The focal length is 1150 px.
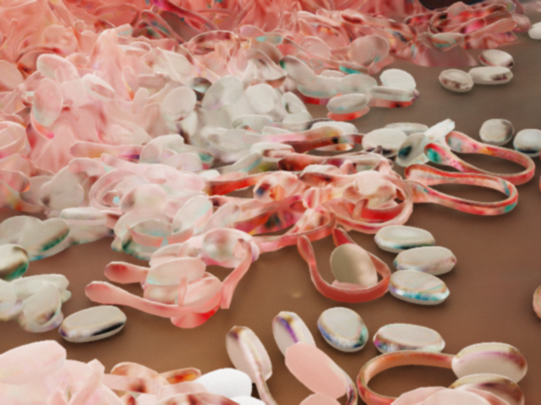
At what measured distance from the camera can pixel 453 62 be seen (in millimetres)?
481

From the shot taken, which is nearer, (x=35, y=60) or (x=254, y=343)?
(x=254, y=343)

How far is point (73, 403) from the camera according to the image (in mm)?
235

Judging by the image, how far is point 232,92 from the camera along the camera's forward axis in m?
0.416

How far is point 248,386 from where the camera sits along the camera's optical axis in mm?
271

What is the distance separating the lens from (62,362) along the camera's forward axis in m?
0.231

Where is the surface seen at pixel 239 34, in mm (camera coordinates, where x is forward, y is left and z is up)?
(489, 13, 71)

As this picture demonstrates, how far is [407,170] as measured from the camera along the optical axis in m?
0.380

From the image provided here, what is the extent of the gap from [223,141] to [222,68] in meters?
0.058

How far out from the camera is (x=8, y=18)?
46.0 centimetres

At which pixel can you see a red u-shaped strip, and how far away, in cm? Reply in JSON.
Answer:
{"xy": [463, 140], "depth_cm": 40.0}

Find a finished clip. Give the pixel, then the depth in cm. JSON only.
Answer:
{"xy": [489, 369], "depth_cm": 27.5}

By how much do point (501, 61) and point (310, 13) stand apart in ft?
0.276

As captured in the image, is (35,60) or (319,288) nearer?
(319,288)

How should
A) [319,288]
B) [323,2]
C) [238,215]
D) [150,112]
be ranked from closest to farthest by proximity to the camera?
[319,288], [238,215], [150,112], [323,2]

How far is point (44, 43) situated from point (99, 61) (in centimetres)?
4.4

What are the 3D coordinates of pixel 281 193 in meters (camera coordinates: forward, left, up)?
(0.356, -0.004, 0.003)

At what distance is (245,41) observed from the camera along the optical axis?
1.529 feet
